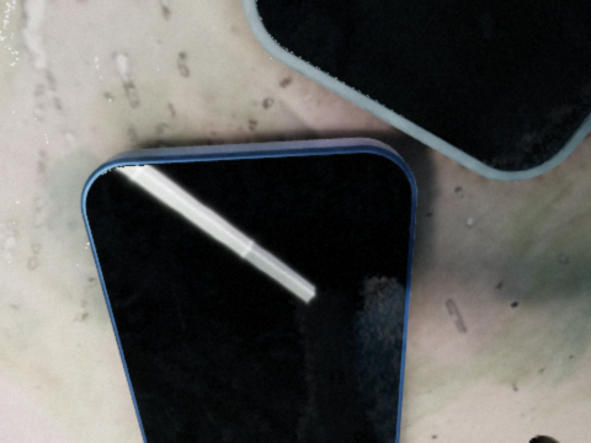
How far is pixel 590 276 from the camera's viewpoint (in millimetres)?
120

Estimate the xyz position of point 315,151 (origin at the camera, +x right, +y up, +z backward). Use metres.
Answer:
(0.004, 0.014, -0.092)

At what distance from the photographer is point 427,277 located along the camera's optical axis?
0.118m

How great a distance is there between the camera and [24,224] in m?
0.108

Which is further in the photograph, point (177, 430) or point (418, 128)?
point (177, 430)

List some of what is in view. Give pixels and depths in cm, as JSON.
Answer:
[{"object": "light blue phone case", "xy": [555, 160], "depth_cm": 9.5}, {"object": "black phone", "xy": [317, 311], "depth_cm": 10.9}]

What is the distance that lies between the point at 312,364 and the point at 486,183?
0.061 m

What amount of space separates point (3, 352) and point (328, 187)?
100mm

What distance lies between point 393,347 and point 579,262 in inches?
2.08

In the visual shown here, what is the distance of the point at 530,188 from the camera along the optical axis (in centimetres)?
10.9

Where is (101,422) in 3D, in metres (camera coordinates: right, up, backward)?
(-0.057, -0.059, -0.135)

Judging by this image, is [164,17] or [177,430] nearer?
[164,17]

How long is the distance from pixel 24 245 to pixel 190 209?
0.152ft

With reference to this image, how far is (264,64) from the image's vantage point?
95 mm

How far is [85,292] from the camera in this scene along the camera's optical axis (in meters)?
0.116

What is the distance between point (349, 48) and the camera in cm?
8.5

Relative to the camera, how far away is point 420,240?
11.4 centimetres
